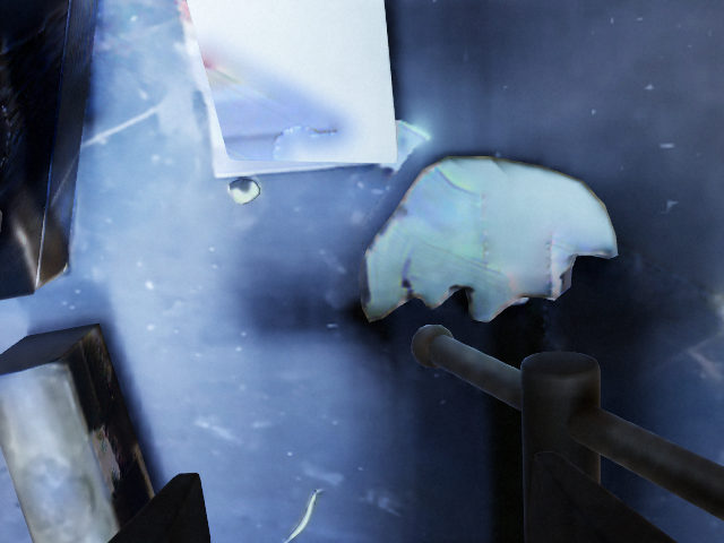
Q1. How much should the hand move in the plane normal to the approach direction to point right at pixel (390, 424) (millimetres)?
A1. Right 10 mm and down 53 mm

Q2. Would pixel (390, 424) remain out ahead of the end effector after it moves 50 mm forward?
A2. Yes

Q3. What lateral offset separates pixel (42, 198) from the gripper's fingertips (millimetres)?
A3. Left 65 mm

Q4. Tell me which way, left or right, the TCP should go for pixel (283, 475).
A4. Left

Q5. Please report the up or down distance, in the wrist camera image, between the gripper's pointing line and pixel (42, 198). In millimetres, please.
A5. Up 12 mm

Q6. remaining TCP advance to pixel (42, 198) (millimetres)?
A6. Approximately 80 mm

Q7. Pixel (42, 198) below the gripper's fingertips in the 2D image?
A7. No

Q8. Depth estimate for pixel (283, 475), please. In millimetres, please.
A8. Approximately 215 mm

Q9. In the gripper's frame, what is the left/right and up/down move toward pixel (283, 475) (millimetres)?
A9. Left 18 mm and down 66 mm

